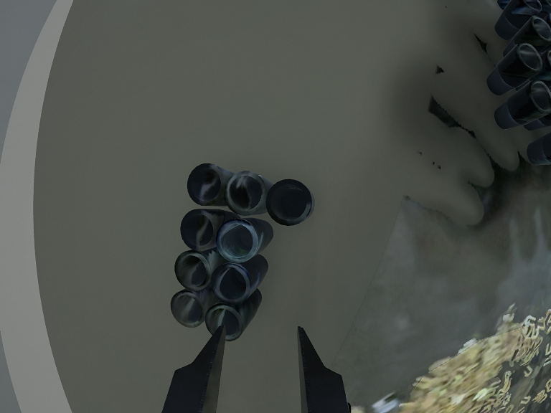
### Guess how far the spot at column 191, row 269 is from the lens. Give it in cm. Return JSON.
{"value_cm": 17}

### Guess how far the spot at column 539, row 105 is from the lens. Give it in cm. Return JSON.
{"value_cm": 12}

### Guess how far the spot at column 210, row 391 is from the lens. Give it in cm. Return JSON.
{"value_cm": 8}

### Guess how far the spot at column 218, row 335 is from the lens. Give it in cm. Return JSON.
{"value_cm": 11}

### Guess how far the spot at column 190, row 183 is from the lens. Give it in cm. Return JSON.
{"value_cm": 15}

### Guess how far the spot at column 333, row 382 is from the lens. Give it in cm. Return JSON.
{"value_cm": 8}

